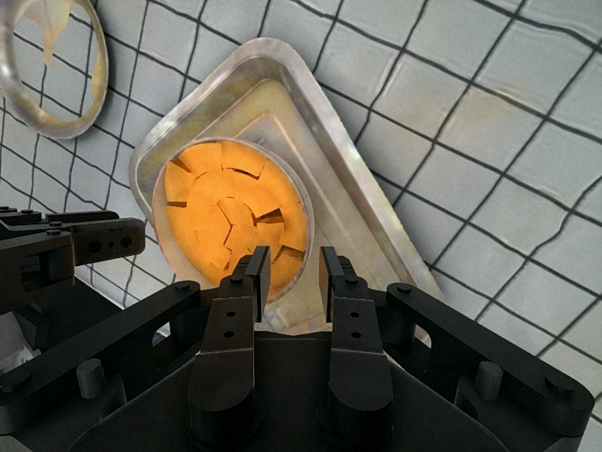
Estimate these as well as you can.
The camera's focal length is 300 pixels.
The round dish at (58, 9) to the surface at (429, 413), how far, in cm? 37.8 centimetres.
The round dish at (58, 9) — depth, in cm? 25.7 centimetres.
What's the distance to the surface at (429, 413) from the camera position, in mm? 61 millimetres.
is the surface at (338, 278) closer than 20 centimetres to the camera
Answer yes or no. Yes.
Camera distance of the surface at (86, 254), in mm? 154 millimetres.
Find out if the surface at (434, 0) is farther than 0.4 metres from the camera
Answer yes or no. No.
